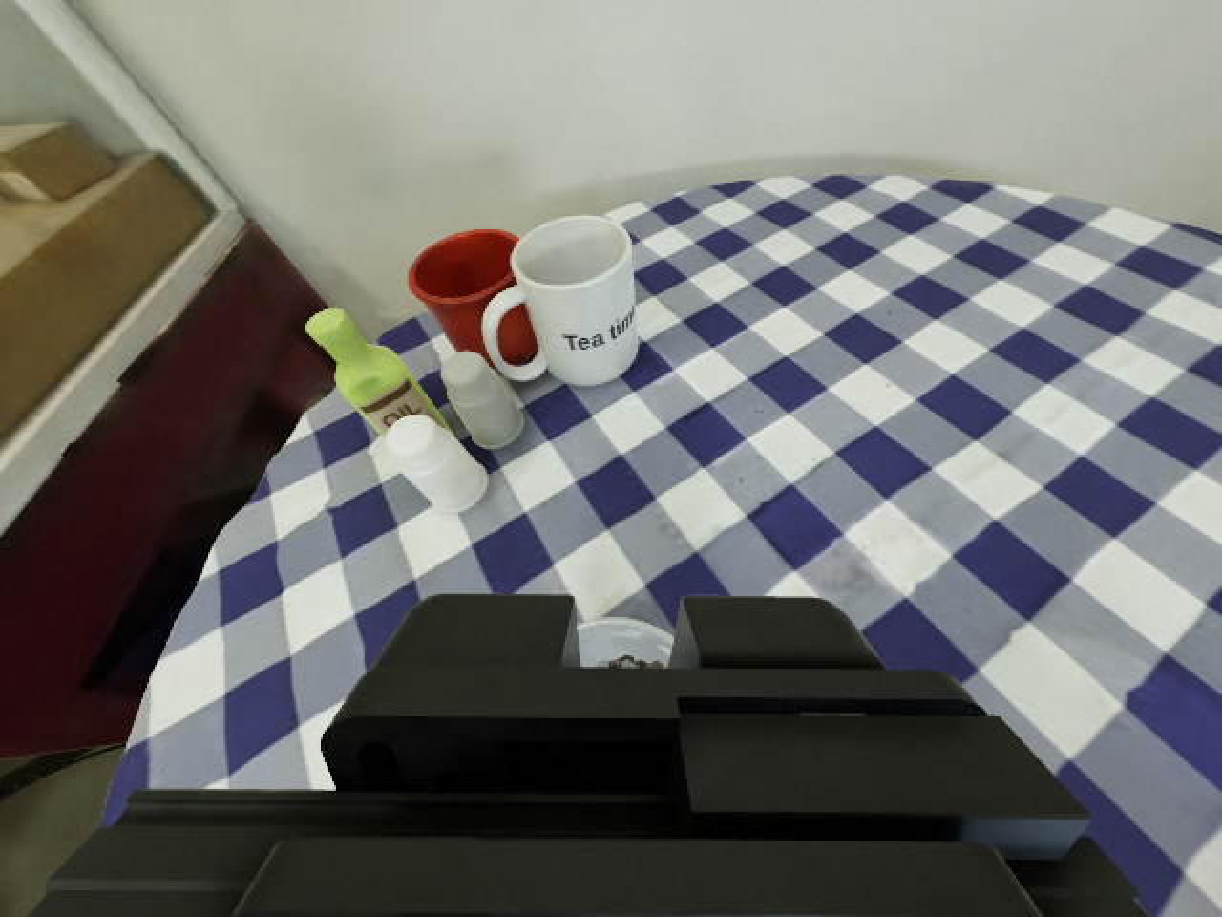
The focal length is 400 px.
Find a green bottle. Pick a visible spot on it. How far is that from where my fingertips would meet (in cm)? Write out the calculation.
Where the fingertips would meet: at (613, 670), depth ≈ 14.8 cm
Green bottle: at (388, 381), depth ≈ 24.6 cm
Ahead = object depth − fingertip depth = 24.6 − 14.8 = 9.8 cm
Right of the fingertips ≈ -13.8 cm
Down from the fingertips ≈ -12.6 cm
Distance = √(ahead² + right² + down²) = √(9.8² + (-13.8)² + (-12.6)²) = 21.1 cm
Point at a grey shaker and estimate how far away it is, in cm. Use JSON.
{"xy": [461, 373], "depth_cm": 25.7}
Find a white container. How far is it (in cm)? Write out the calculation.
Position in the image: (447, 486)
Edge pixels: (397, 422), (475, 504)
Size in pixels = √((475 − 397)² + (504 − 422)²) = 113 px
True size ≈ 7.7 cm
Distance from the camera = focal length × true size / size in pixels = 400 × 7.7 / 113 = 27.3 cm
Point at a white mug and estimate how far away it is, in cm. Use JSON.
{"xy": [558, 264], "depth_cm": 31.8}
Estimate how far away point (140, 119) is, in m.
0.49
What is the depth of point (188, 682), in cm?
24.6
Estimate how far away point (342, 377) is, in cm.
24.0
